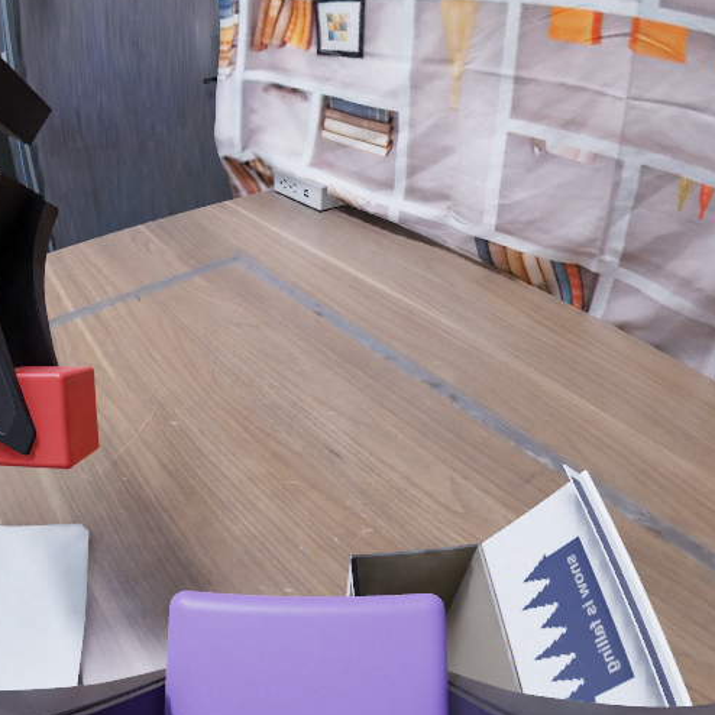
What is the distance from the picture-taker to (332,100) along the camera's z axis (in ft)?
2.587

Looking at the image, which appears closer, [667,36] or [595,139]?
[667,36]

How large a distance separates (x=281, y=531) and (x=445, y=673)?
323 mm

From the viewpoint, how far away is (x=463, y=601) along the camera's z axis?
0.216 m

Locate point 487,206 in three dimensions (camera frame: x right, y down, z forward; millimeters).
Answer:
(174, -198, 664)

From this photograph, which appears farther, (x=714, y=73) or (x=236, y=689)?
(x=714, y=73)

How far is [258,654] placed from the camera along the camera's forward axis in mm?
66

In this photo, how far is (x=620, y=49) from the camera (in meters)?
0.450

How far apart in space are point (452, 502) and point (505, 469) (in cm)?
6.2

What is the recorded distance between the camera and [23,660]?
256 mm

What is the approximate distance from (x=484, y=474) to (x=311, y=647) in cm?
38.1

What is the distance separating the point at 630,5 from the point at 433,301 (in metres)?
0.425

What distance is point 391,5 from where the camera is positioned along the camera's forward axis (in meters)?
0.619

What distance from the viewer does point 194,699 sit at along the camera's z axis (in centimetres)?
6.2

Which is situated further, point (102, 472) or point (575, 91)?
point (575, 91)

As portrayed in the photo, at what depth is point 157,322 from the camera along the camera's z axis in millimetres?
579

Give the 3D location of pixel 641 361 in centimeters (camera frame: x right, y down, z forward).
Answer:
(33.8, 0.9, 56.4)
